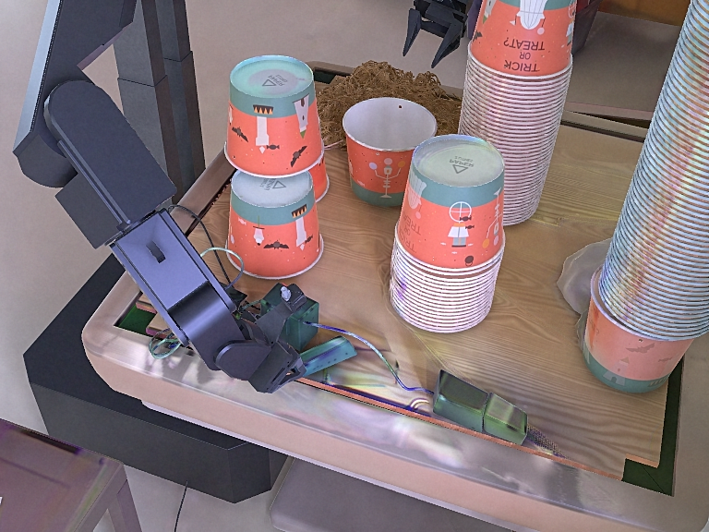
Estimate how far from the lens the dark green adapter seen at (x=450, y=405) is. Use cm. Roughly is fine. Spell it out.
One hundred thirteen centimetres.
Estimate how far from the lens the dark teal block seen at (x=329, y=350) is. Use cm. Roughly is fine. Spell it out.
One hundred twenty centimetres.
Estimate how far from the lens the orange paper cup seen at (x=281, y=114) is. Use cm. Roughly is fine. Spell it out.
One hundred twenty-five centimetres.
